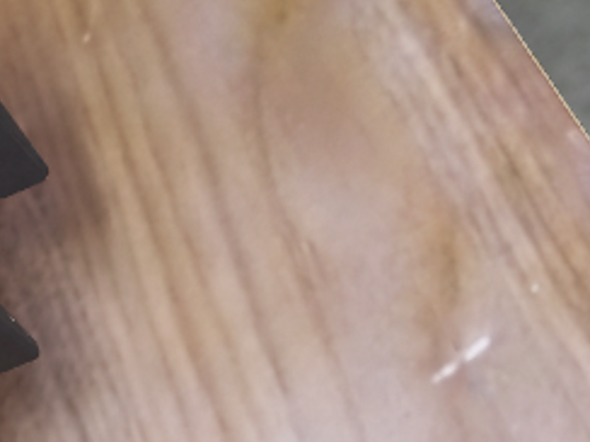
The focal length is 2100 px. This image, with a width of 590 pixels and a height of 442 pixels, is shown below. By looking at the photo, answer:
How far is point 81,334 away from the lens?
451 mm

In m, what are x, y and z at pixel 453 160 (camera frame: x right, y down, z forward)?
(0.032, -0.012, 0.428)

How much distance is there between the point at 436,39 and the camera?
450 mm

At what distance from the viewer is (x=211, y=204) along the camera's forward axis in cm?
45.5

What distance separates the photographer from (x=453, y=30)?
450 millimetres

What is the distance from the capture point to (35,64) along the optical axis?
51.5cm

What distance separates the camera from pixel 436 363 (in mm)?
399

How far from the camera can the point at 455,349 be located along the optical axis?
0.40 m

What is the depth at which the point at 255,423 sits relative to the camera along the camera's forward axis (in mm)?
413

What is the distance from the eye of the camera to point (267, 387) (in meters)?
0.42

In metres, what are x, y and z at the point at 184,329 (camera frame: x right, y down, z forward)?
(-0.023, 0.023, 0.437)
